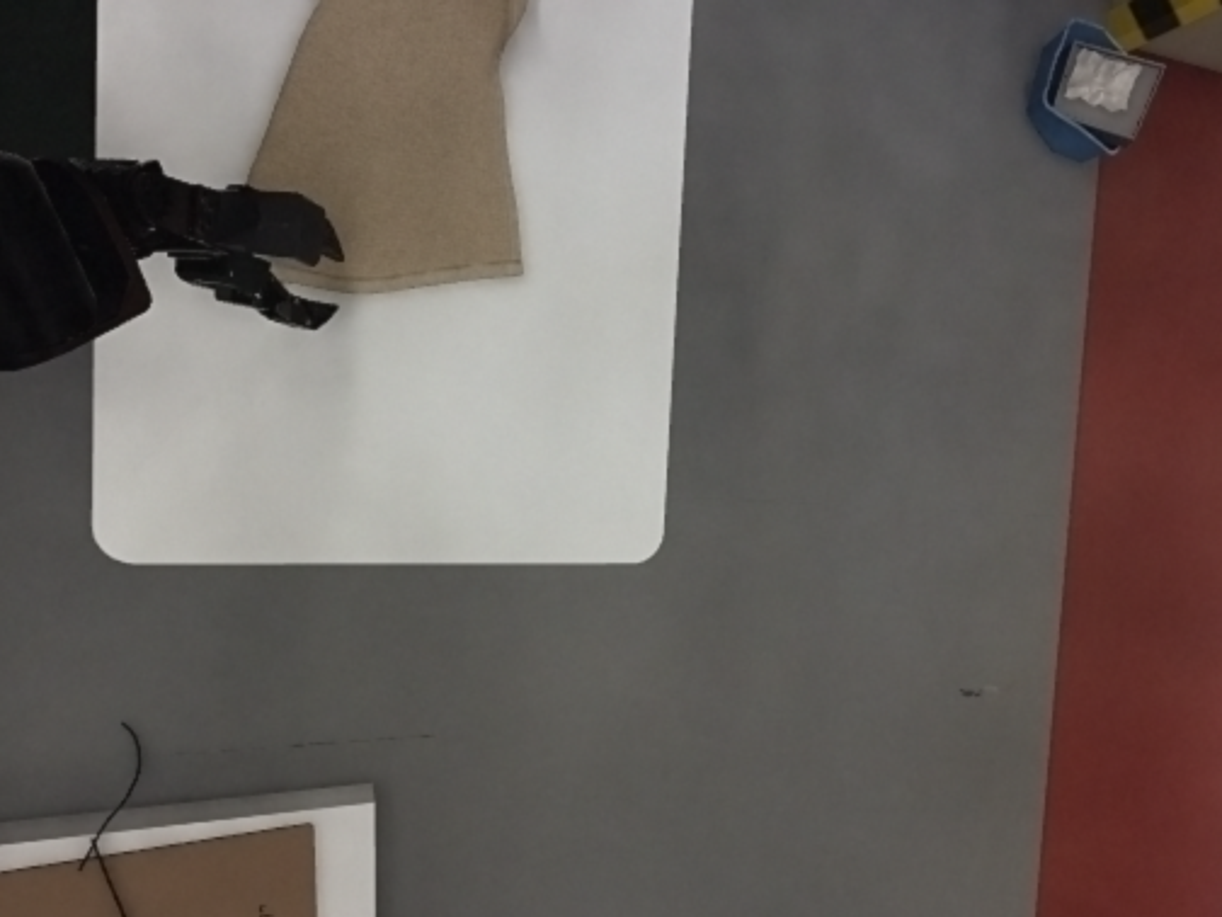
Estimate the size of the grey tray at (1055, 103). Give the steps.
Physical size ~ 23.4 cm
Opposite edges: (1054, 77), (1149, 108)
Size in pixels = sqrt((1149 - 1054)**2 + (108 - 77)**2) = 100 px
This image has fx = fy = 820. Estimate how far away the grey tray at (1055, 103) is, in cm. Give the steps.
Distance from the camera = focal length * physical size / size in pixels = 820 * 23.4 / 100 = 191.9 cm
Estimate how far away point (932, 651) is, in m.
2.106
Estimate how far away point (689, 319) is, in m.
1.827
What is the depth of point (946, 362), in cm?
205.7
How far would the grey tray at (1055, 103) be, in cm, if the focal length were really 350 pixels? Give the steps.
Distance from the camera = focal length * physical size / size in pixels = 350 * 23.4 / 100 = 81.9 cm
